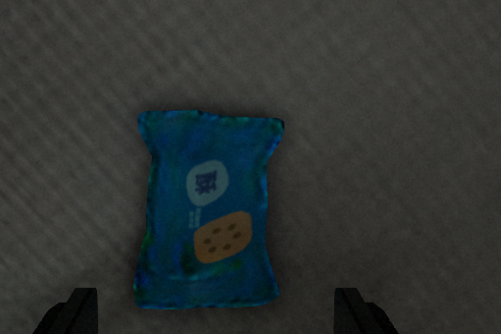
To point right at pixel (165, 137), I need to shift twenty-six millimetres to the left and fifty-two millimetres up.
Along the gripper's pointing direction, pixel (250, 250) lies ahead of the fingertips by sixty-four millimetres.
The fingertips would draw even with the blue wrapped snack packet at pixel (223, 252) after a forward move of fifty-seven millimetres.
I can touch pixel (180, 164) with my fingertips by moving seventeen millimetres to the left, thirty-nine millimetres up and sixty millimetres forward.
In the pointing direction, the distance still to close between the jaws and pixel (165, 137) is sixty-five millimetres.
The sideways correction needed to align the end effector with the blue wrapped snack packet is three millimetres to the right.
